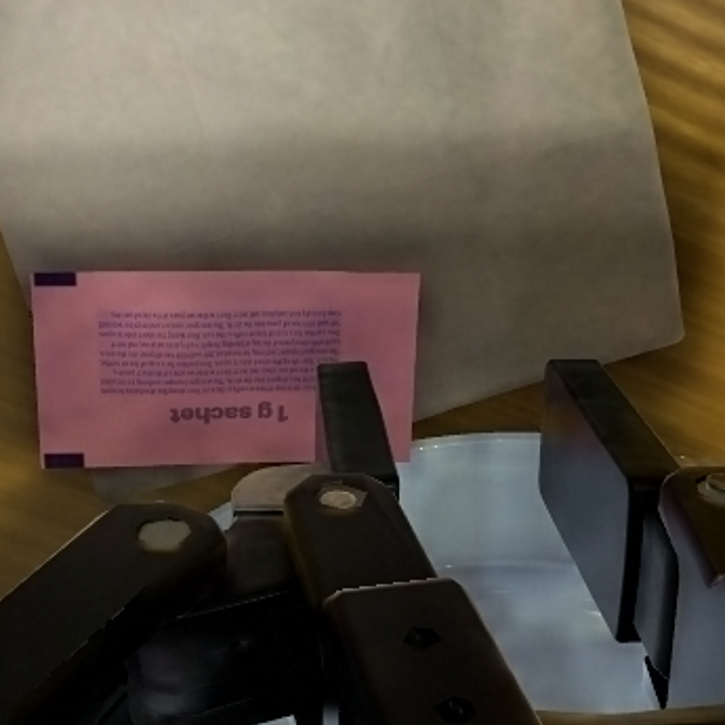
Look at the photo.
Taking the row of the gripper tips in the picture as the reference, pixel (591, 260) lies above it.
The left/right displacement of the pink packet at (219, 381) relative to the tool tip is 34 millimeters to the left.
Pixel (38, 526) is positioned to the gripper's left.
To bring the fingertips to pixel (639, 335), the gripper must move 35 millimeters to the right, 3 millimeters up and 25 millimeters forward.
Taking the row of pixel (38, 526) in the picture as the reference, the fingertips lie above it.
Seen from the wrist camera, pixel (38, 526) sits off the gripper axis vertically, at 34 millimeters down.
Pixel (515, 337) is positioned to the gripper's right.
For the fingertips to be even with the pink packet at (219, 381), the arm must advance 24 millimeters.
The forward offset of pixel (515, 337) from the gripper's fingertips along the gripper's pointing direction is 27 millimeters.
